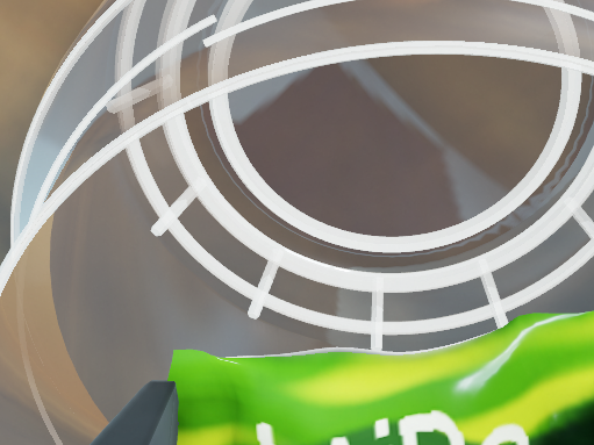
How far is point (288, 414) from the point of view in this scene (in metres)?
0.098

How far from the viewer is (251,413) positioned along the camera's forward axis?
0.100m

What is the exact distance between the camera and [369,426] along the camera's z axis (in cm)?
9.6

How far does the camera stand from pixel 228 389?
102 mm

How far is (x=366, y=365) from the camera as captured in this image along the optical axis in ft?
0.323

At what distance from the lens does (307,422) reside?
0.097m

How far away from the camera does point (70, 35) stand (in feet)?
0.536

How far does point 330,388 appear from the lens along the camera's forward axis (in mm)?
98

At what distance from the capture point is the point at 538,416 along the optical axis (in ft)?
0.324
